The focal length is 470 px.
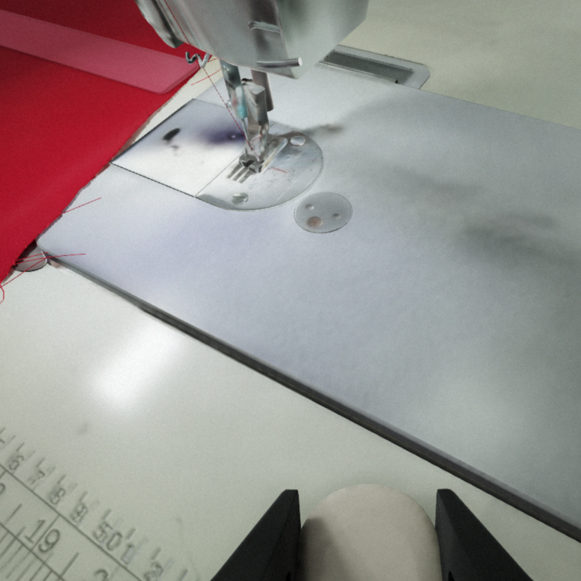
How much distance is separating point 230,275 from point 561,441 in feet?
0.422

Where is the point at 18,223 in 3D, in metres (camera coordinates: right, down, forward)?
(-0.119, -0.030, 0.224)

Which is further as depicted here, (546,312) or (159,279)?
(159,279)

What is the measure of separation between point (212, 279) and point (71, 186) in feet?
0.314

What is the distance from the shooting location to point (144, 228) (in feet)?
0.698

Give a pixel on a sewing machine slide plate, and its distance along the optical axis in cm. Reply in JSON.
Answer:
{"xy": [188, 164], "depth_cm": 23.5}

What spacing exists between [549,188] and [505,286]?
0.198 ft

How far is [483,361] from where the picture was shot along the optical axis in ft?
0.502

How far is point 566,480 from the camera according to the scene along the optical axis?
0.422 feet

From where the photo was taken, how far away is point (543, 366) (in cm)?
14.9

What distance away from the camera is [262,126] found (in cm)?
21.9

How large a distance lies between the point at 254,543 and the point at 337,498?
3.1cm

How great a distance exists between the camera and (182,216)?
0.703 feet

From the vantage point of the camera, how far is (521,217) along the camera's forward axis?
0.187 meters

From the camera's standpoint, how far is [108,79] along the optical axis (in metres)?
0.298

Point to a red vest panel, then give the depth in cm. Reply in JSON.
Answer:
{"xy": [18, 122], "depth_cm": 28.0}

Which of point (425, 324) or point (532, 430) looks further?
point (425, 324)

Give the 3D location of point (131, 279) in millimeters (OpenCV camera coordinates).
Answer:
(-62, -5, 196)

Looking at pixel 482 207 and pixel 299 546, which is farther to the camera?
pixel 482 207
